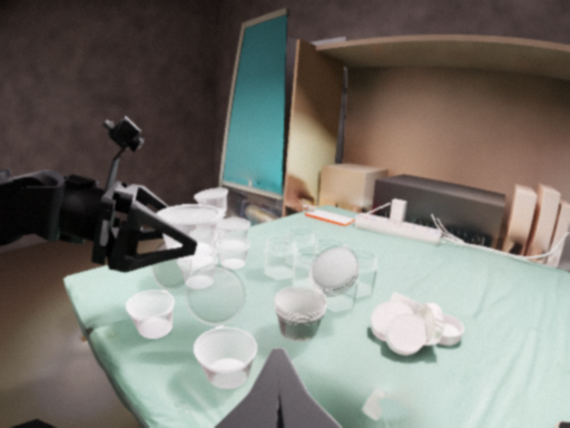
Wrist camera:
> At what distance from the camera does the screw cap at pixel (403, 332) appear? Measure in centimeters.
I'd estimate 33.8 centimeters.
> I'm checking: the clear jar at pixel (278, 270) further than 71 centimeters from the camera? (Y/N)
N
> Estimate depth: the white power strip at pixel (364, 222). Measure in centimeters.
80.8 centimeters.
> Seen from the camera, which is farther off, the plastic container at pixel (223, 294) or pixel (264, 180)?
Pixel (264, 180), it's more distant.
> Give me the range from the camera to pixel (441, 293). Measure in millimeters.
About 476 millimeters.
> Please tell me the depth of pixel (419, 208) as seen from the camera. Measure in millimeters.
853 millimeters.
